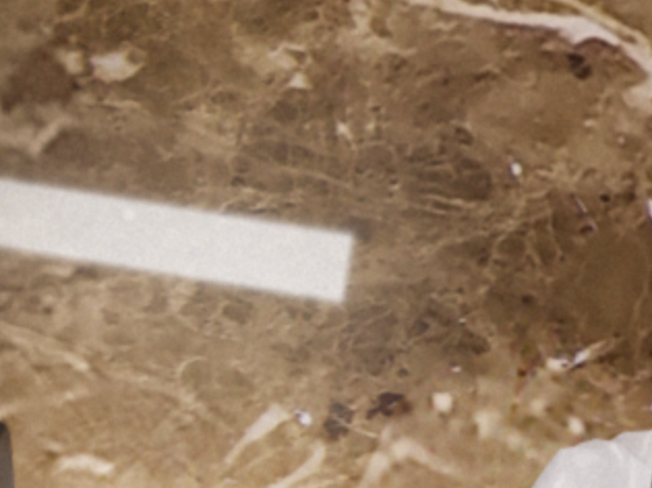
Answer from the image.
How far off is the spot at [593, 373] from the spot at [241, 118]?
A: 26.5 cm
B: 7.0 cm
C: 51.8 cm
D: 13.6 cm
D
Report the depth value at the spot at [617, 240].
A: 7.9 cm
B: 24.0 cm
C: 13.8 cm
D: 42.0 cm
D
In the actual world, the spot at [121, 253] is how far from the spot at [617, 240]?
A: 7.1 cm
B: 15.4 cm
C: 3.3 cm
B
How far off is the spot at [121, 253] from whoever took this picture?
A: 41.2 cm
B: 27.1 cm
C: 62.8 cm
A
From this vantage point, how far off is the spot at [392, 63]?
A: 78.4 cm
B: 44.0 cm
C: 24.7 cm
B
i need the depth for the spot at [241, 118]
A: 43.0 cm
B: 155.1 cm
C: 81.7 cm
A
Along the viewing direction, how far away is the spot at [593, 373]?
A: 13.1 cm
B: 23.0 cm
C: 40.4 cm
C
